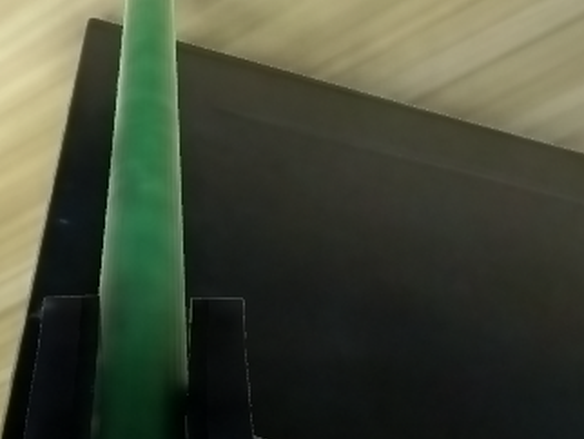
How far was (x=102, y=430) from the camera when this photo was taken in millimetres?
114

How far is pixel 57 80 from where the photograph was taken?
1.074ft

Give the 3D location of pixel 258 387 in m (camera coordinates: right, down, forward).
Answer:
(-0.007, 0.033, 0.174)

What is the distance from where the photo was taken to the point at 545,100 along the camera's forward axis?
0.359 meters

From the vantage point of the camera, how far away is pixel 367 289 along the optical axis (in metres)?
0.220

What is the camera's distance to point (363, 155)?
11.32 inches

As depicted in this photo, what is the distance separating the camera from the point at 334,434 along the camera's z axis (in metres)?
0.172

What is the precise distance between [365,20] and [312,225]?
12.2 centimetres

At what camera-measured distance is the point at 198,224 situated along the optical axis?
0.216 m

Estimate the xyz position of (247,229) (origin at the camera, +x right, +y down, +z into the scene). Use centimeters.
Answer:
(-1.1, 0.3, 22.2)

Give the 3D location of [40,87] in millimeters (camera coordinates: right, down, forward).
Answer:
(-95, -50, 328)

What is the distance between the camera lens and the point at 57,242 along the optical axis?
18.8cm

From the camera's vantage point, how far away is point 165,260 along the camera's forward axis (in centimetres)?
14.6
